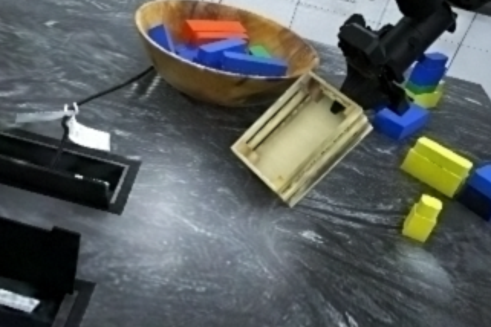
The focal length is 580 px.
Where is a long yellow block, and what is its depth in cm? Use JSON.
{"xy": [429, 153], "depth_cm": 96.2}
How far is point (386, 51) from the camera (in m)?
0.817
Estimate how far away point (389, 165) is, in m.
1.001
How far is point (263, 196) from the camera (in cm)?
84.7
